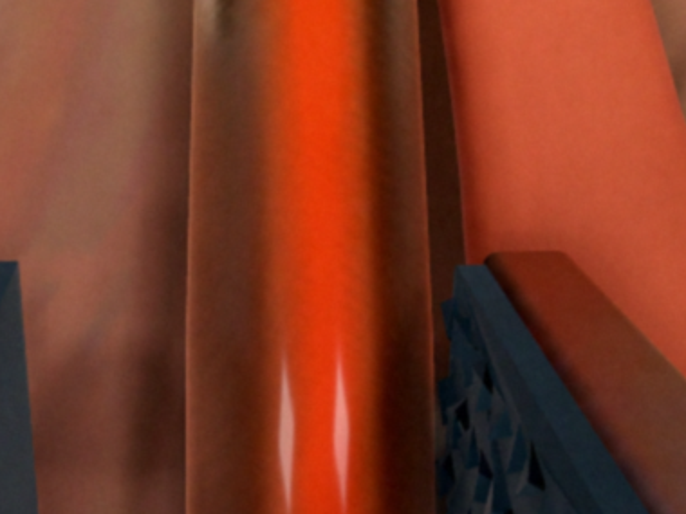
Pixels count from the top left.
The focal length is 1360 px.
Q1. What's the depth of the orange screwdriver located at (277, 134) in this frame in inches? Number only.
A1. 3.8

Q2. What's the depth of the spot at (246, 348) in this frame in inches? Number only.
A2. 3.7

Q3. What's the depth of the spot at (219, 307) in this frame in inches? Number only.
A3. 3.7

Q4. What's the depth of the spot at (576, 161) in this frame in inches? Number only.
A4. 4.1

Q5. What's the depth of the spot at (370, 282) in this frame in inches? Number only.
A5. 3.7

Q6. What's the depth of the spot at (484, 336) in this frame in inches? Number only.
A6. 3.3

